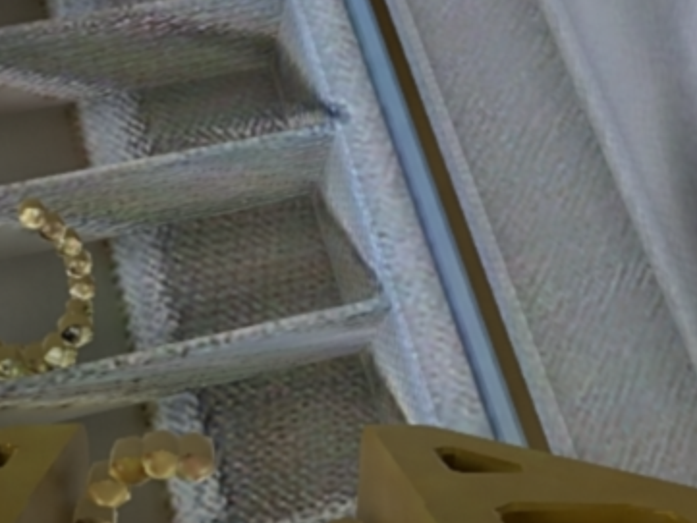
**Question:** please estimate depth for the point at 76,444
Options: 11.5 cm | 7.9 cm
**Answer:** 7.9 cm

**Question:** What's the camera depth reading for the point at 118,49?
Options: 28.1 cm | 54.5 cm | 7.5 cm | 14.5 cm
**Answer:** 14.5 cm

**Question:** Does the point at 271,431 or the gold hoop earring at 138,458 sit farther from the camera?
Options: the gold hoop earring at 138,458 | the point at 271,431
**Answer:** the point at 271,431

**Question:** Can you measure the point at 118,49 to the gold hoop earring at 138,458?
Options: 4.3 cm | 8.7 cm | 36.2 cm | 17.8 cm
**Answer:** 8.7 cm

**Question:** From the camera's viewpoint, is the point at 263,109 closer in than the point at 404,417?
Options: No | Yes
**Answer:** No

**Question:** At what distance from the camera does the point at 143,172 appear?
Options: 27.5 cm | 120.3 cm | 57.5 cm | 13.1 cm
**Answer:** 13.1 cm

